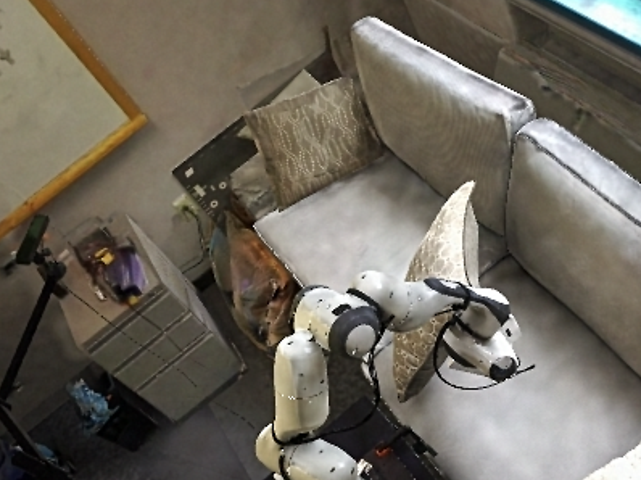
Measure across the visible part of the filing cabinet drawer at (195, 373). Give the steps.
Physical size ≈ 37.3 cm
Opposite edges: (155, 405), (227, 349)
Size in the image = √((227 - 155)² + (405 - 349)²) = 91 px
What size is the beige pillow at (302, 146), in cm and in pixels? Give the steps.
Physical size ≈ 43.6 cm
Opposite edges: (262, 162), (368, 122)
Size in the image = √((368 - 262)² + (162 - 122)²) = 113 px
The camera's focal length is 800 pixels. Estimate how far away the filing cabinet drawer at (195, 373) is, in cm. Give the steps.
Distance from the camera = focal length · physical size / size in the image = 800 · 37.3 / 91 = 327.9 cm
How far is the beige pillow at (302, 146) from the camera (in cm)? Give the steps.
Distance from the camera = focal length · physical size / size in the image = 800 · 43.6 / 113 = 308.7 cm
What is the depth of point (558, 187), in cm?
229.1
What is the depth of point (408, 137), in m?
2.908
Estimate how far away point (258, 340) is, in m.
3.247
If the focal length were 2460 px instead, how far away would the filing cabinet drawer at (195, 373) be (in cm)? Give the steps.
Distance from the camera = focal length · physical size / size in the image = 2460 · 37.3 / 91 = 1008.3 cm
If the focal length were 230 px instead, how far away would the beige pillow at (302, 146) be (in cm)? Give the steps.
Distance from the camera = focal length · physical size / size in the image = 230 · 43.6 / 113 = 88.7 cm
